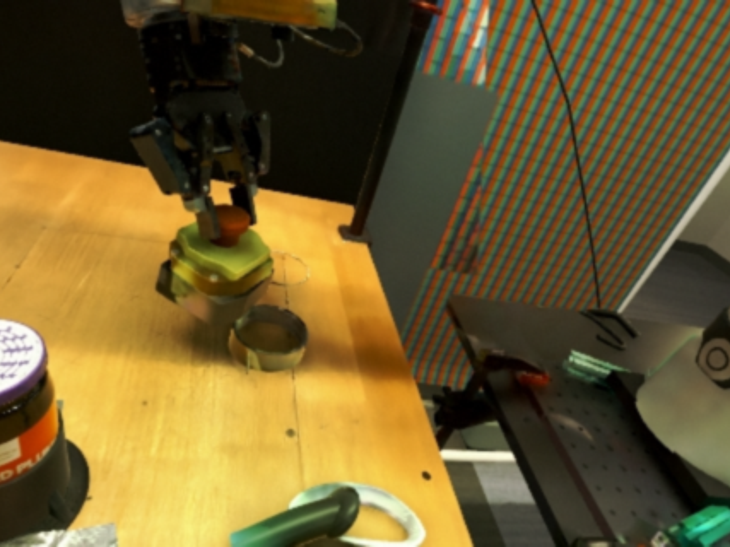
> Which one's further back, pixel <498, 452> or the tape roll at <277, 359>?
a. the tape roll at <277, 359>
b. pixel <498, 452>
b
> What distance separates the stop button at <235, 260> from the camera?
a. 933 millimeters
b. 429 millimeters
b
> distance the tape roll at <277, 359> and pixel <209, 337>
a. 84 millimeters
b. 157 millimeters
a
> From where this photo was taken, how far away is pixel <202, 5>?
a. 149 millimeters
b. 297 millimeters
b
